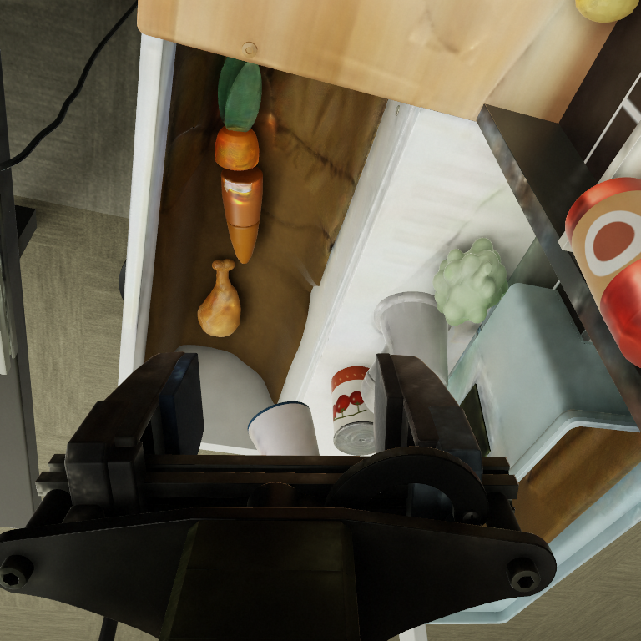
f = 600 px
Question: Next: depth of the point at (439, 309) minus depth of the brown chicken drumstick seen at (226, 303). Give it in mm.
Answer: -168

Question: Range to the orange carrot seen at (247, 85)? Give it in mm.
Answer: 432

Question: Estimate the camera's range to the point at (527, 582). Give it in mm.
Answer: 107

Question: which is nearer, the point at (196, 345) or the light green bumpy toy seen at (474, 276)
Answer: light green bumpy toy seen at (474, 276)

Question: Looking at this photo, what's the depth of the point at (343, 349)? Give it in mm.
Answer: 480

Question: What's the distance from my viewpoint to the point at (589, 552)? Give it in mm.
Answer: 386

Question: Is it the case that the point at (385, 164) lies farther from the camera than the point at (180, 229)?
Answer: No.

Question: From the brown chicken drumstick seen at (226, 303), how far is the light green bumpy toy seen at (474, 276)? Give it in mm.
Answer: 284

